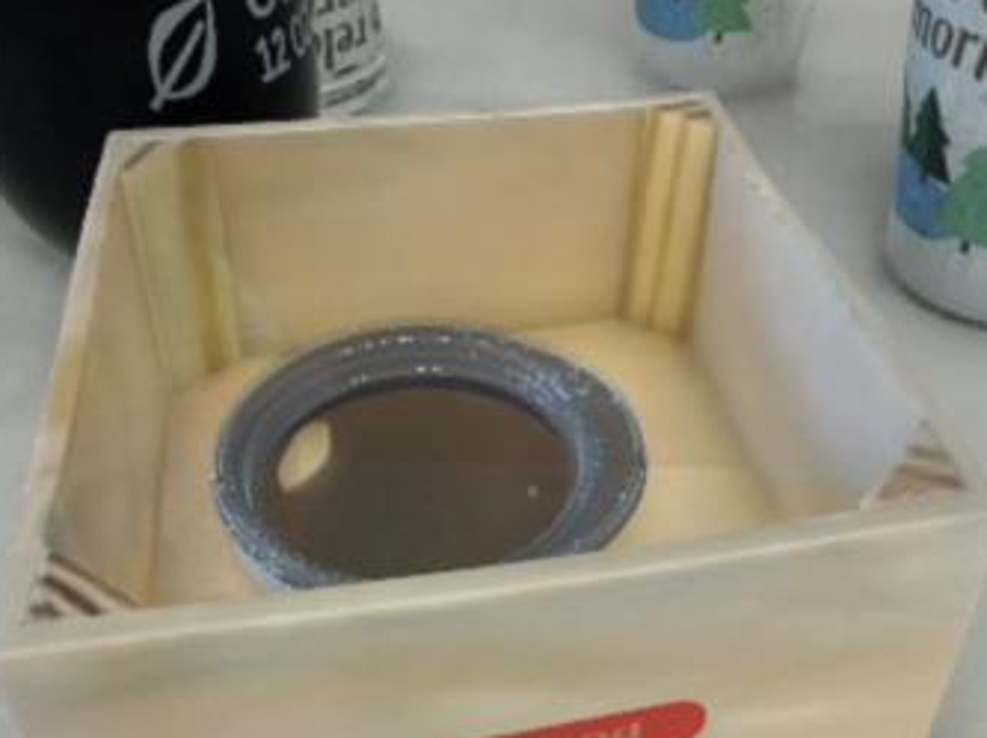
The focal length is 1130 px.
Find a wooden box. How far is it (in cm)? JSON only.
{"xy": [632, 232], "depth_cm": 27.1}
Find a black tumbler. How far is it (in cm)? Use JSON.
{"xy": [84, 4], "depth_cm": 23.6}
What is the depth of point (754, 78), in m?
0.396
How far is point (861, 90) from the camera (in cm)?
40.6
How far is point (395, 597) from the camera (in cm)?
14.1
